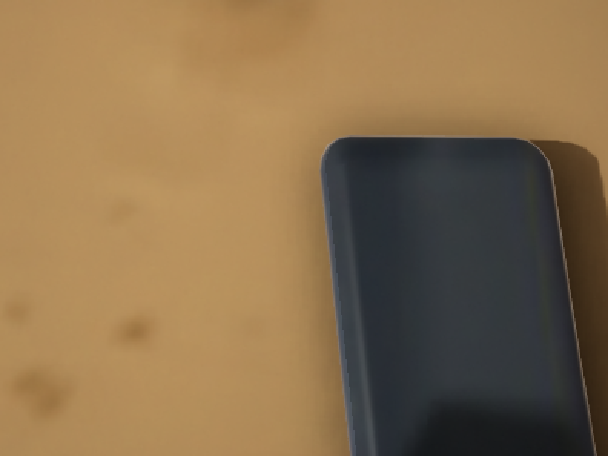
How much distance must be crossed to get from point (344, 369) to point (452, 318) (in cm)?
1.8

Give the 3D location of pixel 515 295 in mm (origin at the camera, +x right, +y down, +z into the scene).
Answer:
(31, 10, 156)

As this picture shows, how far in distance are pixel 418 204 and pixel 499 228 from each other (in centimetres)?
1.3

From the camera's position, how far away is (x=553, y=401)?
153mm

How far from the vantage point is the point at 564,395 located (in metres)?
0.153

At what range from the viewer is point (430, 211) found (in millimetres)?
160

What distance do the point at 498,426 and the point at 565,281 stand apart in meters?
0.024

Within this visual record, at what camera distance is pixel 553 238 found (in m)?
0.158

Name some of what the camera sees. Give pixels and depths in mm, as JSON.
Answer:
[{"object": "dark bar", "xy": [433, 335], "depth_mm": 156}]

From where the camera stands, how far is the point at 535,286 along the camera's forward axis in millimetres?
156

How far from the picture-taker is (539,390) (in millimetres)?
154

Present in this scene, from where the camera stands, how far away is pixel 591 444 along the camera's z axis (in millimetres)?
153

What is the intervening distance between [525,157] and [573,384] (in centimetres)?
3.5

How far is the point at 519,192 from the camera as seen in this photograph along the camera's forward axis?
159 mm

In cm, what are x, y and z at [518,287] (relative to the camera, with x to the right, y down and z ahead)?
(3.2, 0.9, 15.7)
